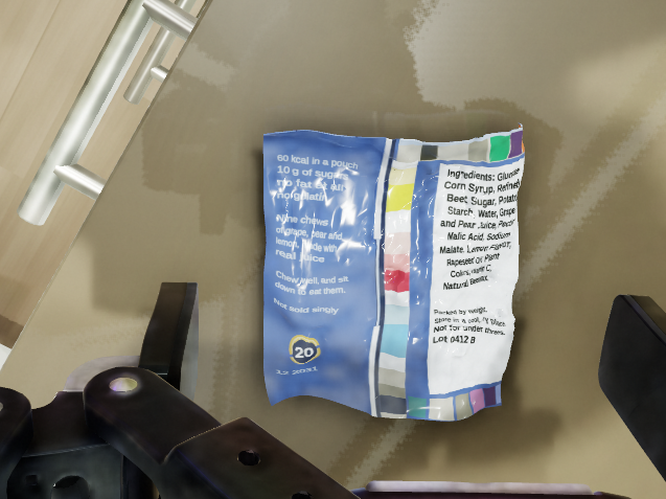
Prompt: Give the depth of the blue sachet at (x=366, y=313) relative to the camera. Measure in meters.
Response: 0.193 meters

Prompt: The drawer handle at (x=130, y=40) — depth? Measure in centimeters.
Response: 28.5 centimeters

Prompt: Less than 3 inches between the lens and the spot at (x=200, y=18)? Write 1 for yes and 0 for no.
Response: 0

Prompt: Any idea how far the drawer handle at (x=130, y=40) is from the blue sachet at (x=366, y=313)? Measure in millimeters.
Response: 156 millimeters

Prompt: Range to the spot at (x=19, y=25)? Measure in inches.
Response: 40.7 inches

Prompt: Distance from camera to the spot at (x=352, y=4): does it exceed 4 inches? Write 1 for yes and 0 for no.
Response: 1

